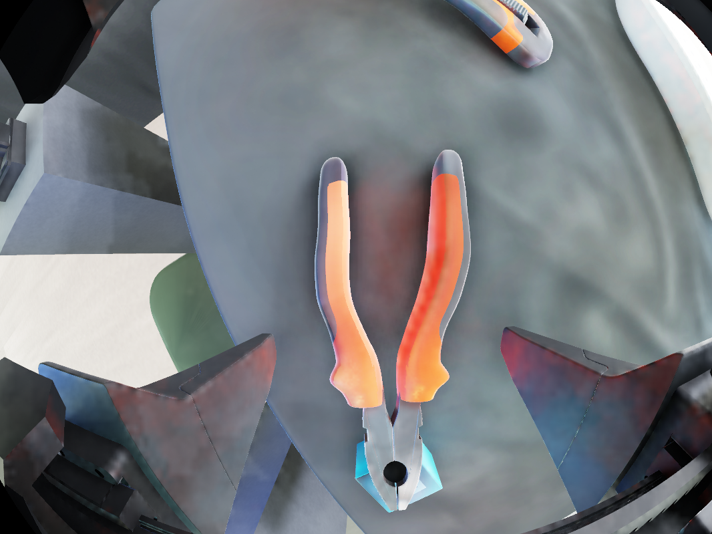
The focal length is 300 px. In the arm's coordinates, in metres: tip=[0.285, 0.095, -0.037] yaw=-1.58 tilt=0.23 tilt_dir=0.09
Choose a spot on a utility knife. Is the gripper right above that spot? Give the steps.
Utility knife: at (499, 7)
Going straight down, the gripper lands at: (387, 326)
Error right in the picture ≈ 0.061 m
Error up in the picture ≈ 0.166 m
Picture right, in the arm's axes = (cos(yaw), sin(yaw)) = (cos(-1.58), sin(-1.58)) = (-0.009, -1.000)
Picture up, in the arm's axes = (-sin(yaw), cos(yaw)) = (1.000, -0.009)
Move = error right × picture right + error up × picture up = 0.061 × (-0.009, -1.000) + 0.166 × (1.000, -0.009) = (0.165, -0.062) m
Target = tip + move = (0.285, 0.095) + (0.165, -0.062) = (0.450, 0.033) m
Distance to move = √(0.165² + (-0.062)²) = 0.176 m
Lined up (within 0.02 m)? 0.176 ≥ 0.02, so no
